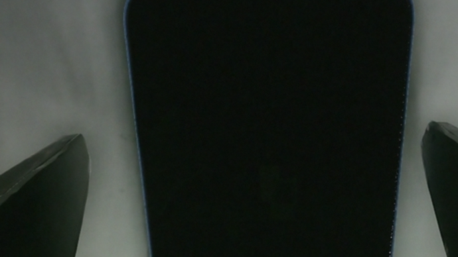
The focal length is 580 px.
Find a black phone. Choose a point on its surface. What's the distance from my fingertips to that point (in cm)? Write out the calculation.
Where the fingertips would meet: pixel (253, 124), depth: about 14.3 cm
Black phone: pixel (287, 190), depth: about 15.8 cm
Forward = object depth - fingertip depth = 15.8 - 14.3 = 1.5 cm
Right of the fingertips: about 0.9 cm
Down from the fingertips: about 1.9 cm
Straight-line distance = sqrt(forward^2 + right^2 + down^2) = sqrt(1.5^2 + 0.9^2 + 1.9^2) = 2.6 cm
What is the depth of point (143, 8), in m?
0.14
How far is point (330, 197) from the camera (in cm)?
15.9
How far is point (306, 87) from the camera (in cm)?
14.6
